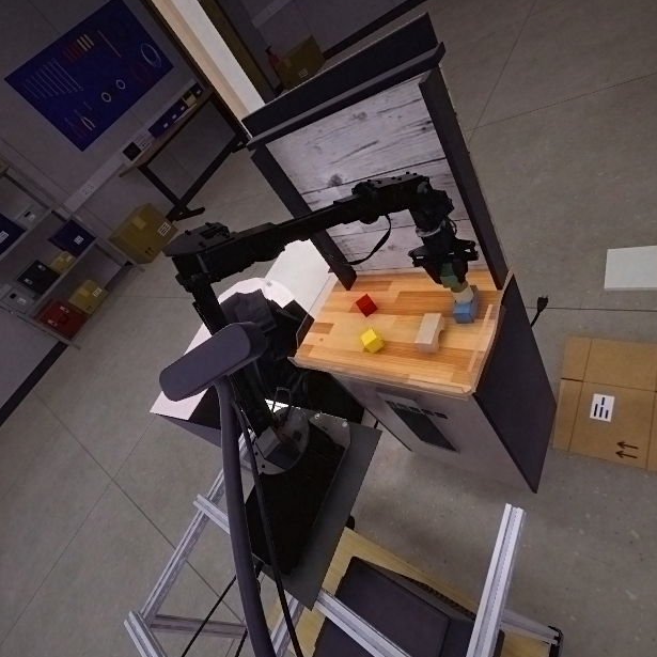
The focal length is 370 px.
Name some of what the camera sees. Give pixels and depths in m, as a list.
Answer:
- dark rectangular panel [438,439]: 0.829 m
- blue block [459,311]: 0.606 m
- natural wood arch block [427,343]: 0.602 m

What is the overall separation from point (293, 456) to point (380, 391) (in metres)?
0.293

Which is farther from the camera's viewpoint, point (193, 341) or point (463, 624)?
point (193, 341)

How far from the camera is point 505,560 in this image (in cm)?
41.9

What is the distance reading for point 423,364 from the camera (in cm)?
61.8

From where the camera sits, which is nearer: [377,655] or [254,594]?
[254,594]

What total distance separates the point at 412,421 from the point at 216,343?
62.8 cm

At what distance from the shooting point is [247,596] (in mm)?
227

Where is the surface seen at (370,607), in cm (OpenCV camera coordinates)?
(5.8, 38.7, 50.8)

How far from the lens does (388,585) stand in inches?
20.14

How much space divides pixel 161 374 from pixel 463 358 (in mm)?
457

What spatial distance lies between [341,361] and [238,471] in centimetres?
48.4

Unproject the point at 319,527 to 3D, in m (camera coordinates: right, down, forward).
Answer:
(-0.012, 0.288, 0.530)

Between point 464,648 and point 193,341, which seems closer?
point 464,648

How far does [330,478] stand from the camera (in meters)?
0.559

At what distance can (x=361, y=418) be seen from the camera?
1282 millimetres

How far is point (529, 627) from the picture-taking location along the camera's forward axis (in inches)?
20.84

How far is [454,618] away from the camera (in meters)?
0.474
